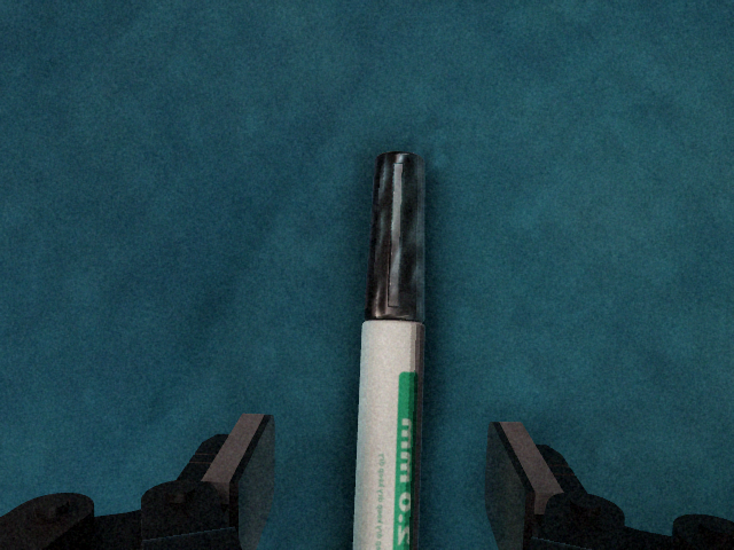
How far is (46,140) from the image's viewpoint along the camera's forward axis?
192 millimetres

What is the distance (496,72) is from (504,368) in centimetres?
8.4

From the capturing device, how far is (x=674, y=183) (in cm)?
18.7

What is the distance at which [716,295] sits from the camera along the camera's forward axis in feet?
0.60

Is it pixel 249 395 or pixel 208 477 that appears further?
pixel 249 395

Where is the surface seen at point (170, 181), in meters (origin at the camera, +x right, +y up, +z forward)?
(-0.055, 0.026, 0.190)

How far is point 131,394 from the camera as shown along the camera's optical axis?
181mm

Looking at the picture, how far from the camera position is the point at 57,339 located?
7.22 inches

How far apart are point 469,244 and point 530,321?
26 millimetres

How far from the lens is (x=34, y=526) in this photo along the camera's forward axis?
100 millimetres

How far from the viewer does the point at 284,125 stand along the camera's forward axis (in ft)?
0.63

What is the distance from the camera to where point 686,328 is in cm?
18.1

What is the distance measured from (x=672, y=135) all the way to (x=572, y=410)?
82 millimetres

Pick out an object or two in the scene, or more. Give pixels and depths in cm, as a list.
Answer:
- white marker [382, 409]: 16.3 cm

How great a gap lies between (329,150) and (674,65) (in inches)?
4.00

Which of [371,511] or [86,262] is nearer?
[371,511]

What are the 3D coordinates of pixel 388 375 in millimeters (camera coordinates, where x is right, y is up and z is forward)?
(5, -24, 164)

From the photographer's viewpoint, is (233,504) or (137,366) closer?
(233,504)
